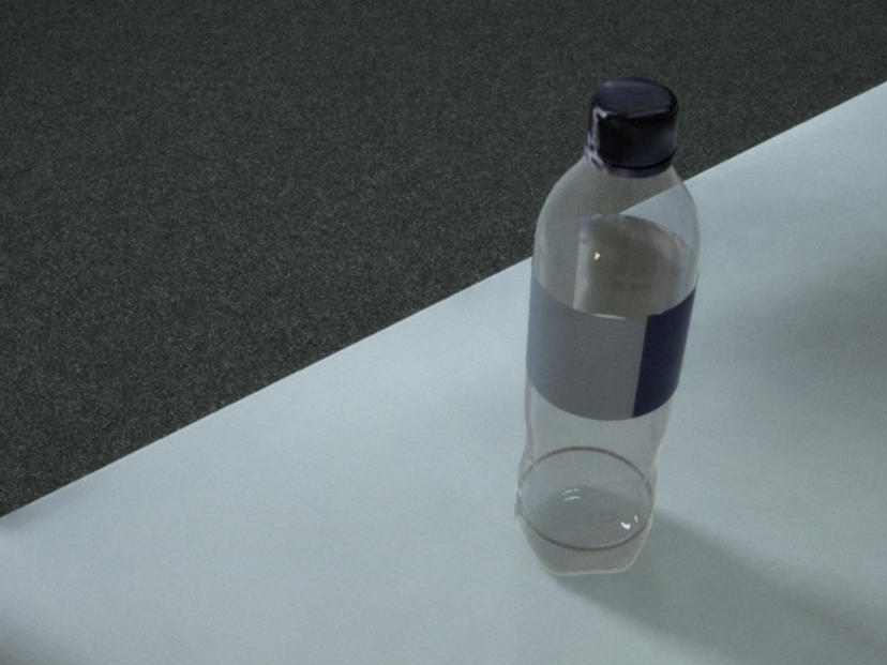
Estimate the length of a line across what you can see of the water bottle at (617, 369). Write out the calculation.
Real size: about 5.9 cm
Edge pixels: (526, 359), (680, 376)
Apparent size = sqrt((680 - 526)^2 + (376 - 359)^2) = 155 px
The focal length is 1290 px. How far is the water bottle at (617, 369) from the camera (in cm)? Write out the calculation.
Distance = focal length * real size / apparent size = 1290 * 5.9 / 155 = 49.1 cm
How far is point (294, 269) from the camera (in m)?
2.104
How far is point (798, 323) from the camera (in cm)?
69.6
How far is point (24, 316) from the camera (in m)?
1.983
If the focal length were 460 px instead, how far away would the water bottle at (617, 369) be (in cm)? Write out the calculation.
Distance = focal length * real size / apparent size = 460 * 5.9 / 155 = 17.5 cm
